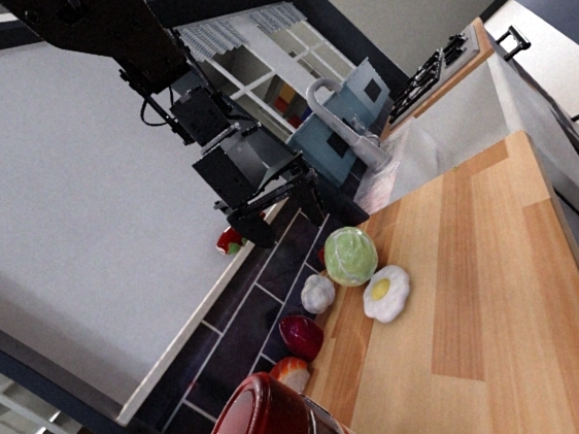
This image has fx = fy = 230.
Prompt: From this vantage point, how far off is the toy vegetable located at (299, 342)? Round it.
Response: about 25cm

Prompt: The point at (31, 353) is how far from the camera? Round it.
Response: about 18cm

Prompt: Depth reading at the point at (544, 202)? Round it.
Response: about 15cm

Prompt: The green toy cabbage located at (350, 245) closer than 10cm to the lens? True or false?
Response: false

Prompt: What distance separates the point at (505, 347) from the camera? Round it.
Response: about 12cm

